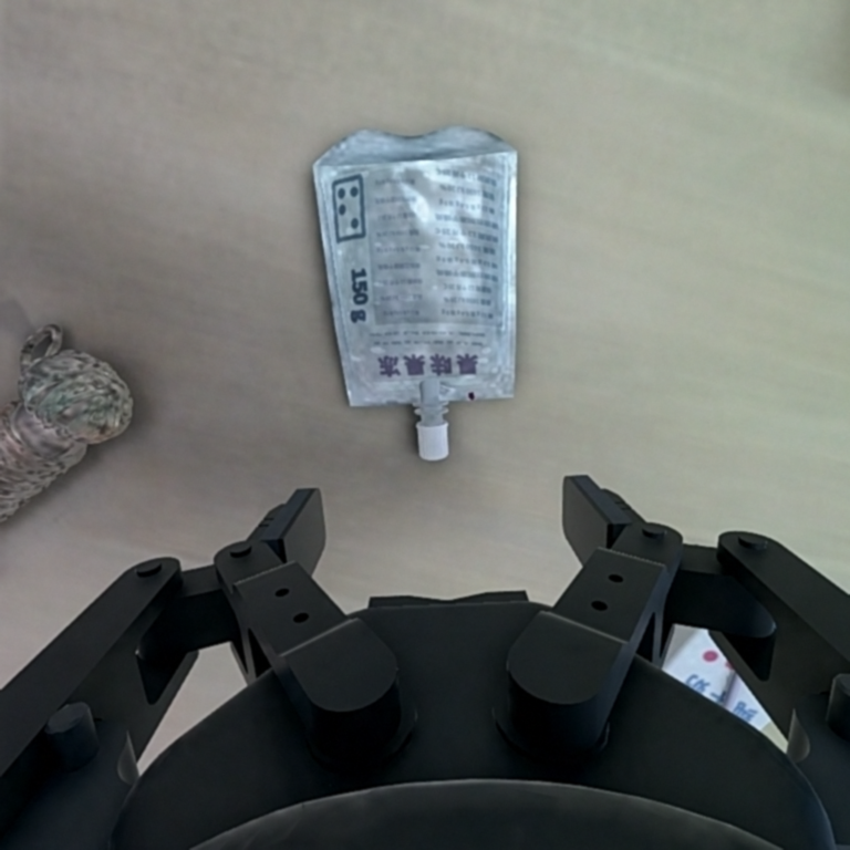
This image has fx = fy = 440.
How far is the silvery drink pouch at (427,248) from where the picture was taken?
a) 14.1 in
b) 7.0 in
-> b) 7.0 in
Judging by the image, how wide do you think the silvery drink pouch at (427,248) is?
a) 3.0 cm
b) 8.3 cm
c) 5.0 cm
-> b) 8.3 cm
